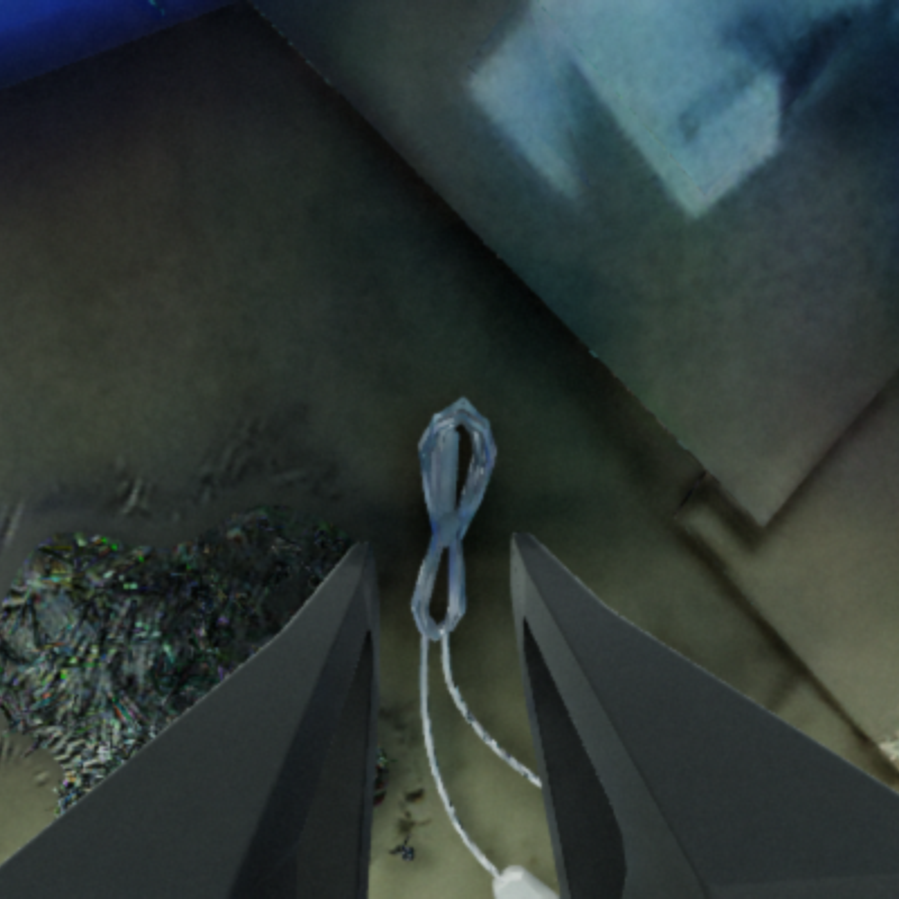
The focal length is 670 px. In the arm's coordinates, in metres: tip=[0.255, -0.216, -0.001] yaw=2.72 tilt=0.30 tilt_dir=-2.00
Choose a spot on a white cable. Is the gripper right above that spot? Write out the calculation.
White cable: pixel (439, 504)
Where the gripper would land: (440, 523)
Offset right in the image ≈ -0.001 m
Offset up in the image ≈ 0.004 m
Image right, in the arm's axes = (cos(yaw), sin(yaw)) = (cos(2.72), sin(2.72)) = (-0.912, 0.409)
Image up, in the arm's axes = (-sin(yaw), cos(yaw)) = (-0.409, -0.912)
Move = offset right * image right + offset up * image up = -0.001 * (-0.912, 0.409) + 0.004 * (-0.409, -0.912) = (-0.001, -0.004) m
Target = tip + move = (0.255, -0.216) + (-0.001, -0.004) = (0.254, -0.220) m
Length of the move = sqrt((-0.001)^2 + (-0.004)^2) = 0.004 m
Lined up (within 0.02 m)? 0.004 < 0.02, so yes
